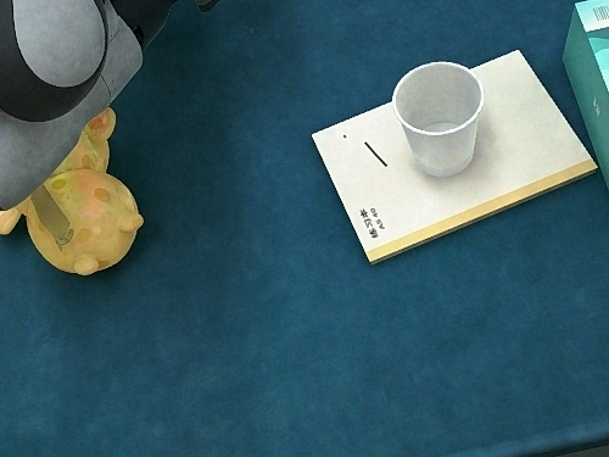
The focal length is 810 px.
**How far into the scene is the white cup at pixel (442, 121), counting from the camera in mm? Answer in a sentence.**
I'd say 722 mm.

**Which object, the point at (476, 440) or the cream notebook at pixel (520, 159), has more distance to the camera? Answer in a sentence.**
The cream notebook at pixel (520, 159) is the farther one.

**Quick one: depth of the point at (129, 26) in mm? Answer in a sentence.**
I'd estimate 632 mm.

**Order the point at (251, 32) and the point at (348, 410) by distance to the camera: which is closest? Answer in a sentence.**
The point at (348, 410) is nearer the lens.

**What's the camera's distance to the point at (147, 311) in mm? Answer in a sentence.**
That's 708 mm.

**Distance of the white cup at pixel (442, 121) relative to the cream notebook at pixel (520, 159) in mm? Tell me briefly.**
Estimated: 76 mm.

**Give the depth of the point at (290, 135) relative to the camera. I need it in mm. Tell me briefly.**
768 mm, roughly.

